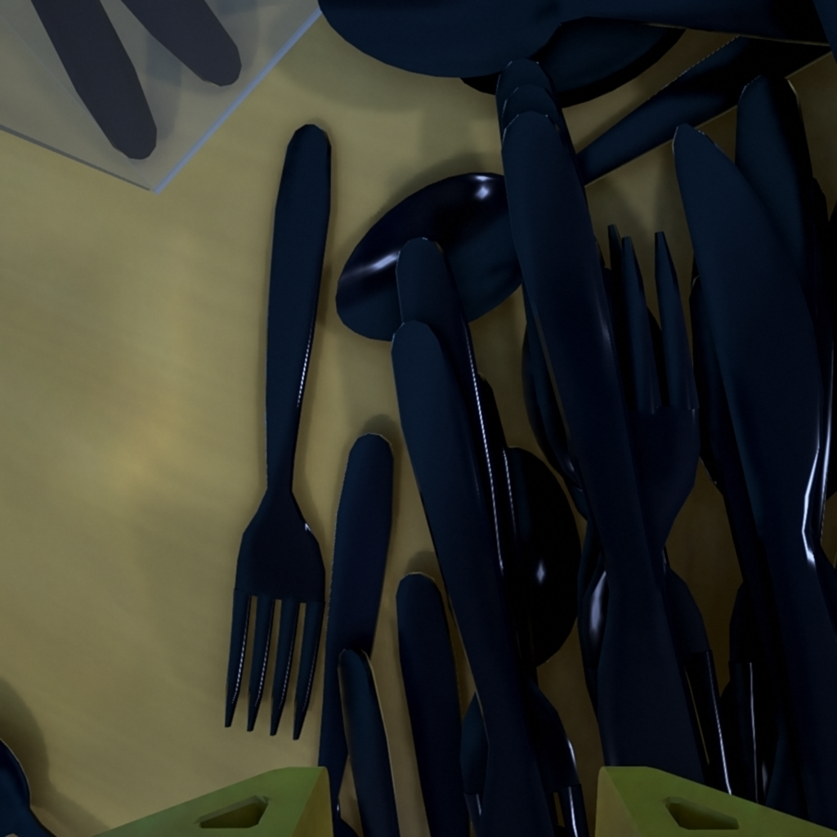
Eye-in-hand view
Relative to the end effector, the dark blue fork at [293, 578] falls on the left.
The forward distance from the fingertips along the gripper's axis to the dark blue knife at [643, 717] is 2.3 inches.
The off-center distance of the dark blue utensil at [355, 663] from the gripper centerline is 0.8 inches to the left.
The lateral move that lines the hand up with the dark blue knife at [643, 717] is 1.4 inches to the right.
Distance from the fingertips to the spot at pixel [346, 719]: 4.6 inches.
Straight-line range from the fingertips to the spot at pixel [669, 18]: 5.6 inches.
